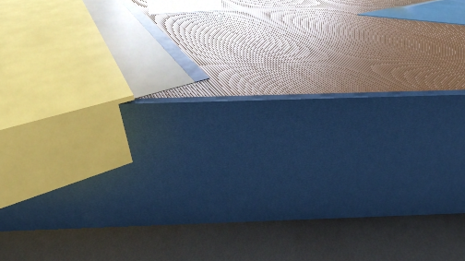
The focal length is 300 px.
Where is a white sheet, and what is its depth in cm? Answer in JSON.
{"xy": [187, 7], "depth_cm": 135.8}
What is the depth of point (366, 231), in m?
0.977
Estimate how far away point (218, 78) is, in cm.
81.7
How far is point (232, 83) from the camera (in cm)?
79.6
